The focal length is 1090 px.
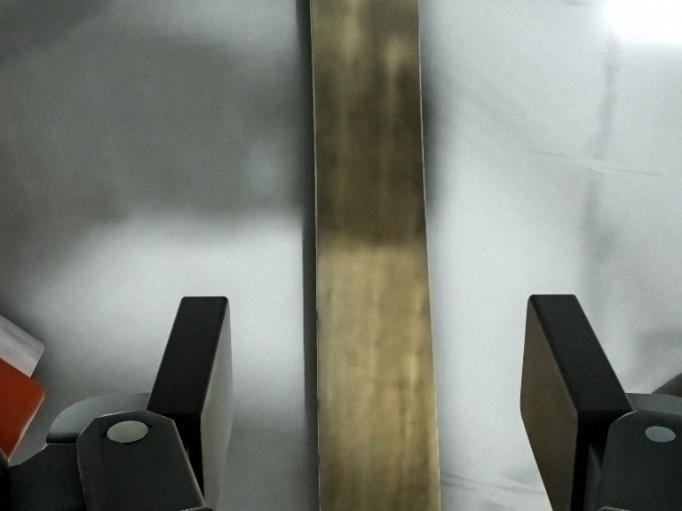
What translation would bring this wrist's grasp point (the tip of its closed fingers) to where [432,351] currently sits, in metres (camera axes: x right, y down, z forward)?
(0.014, 0.006, 0.061)

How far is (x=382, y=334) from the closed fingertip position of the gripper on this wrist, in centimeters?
5.8

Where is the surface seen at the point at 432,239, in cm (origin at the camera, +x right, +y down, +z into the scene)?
(2.0, -0.3, 23.3)

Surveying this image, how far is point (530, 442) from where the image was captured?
0.540 feet

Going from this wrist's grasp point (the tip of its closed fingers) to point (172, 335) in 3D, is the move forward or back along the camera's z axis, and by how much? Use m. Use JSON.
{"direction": "back", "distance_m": 0.021}

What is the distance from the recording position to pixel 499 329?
0.792 feet

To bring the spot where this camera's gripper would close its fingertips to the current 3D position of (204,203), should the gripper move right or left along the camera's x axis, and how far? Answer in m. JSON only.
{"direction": "left", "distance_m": 0.034}

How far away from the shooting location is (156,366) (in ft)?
0.799

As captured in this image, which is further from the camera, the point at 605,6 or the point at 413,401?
the point at 413,401

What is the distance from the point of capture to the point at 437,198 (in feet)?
0.753

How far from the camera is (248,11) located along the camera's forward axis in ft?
0.701

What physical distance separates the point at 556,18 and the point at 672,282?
0.213ft

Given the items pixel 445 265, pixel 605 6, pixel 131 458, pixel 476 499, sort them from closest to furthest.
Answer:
pixel 131 458 → pixel 605 6 → pixel 445 265 → pixel 476 499

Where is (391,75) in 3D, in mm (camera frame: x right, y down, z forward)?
(10, -35, 210)

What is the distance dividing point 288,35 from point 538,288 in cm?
7.7

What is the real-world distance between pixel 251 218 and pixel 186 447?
10.3 centimetres

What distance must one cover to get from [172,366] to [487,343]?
11.4 centimetres

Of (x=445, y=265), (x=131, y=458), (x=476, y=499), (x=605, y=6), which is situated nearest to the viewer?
(x=131, y=458)

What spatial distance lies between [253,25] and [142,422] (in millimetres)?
111

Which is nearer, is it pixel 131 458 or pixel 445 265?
pixel 131 458

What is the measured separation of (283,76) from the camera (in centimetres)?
21.9

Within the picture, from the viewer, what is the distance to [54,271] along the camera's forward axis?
0.234 meters

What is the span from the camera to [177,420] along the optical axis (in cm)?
13.2

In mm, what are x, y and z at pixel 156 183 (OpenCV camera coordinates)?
(-39, -15, 227)

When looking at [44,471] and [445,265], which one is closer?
[44,471]

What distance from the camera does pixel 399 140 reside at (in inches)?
8.45

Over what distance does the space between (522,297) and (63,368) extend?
0.104m
